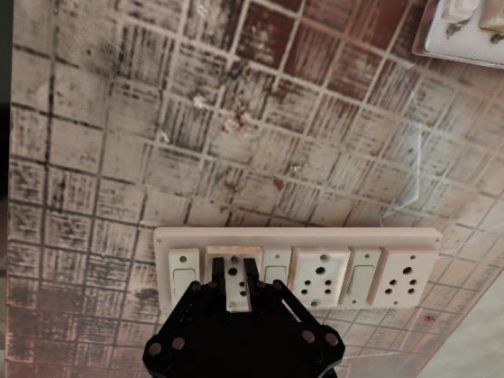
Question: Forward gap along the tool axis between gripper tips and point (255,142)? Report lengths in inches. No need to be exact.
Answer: Around 1 in

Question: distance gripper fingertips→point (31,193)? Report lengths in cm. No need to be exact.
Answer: Around 15 cm

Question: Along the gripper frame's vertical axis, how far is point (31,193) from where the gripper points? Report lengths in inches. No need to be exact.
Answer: 2 in up

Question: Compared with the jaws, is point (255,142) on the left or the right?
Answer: Right

